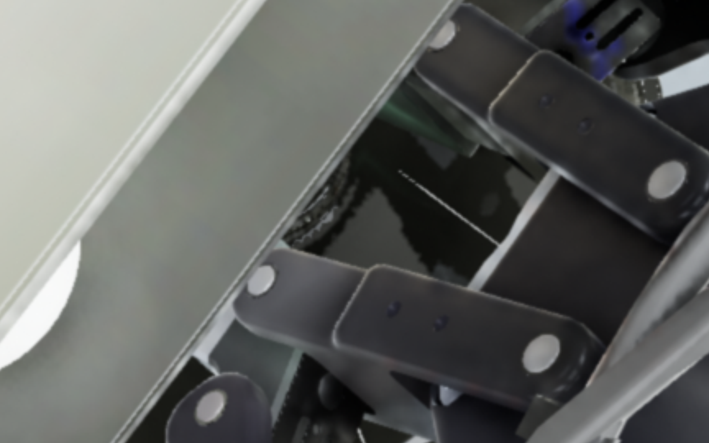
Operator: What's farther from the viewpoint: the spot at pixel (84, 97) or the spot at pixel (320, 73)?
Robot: the spot at pixel (320, 73)
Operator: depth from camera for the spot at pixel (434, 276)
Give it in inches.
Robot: 23.0 in
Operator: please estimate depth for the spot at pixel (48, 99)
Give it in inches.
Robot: 11.9 in
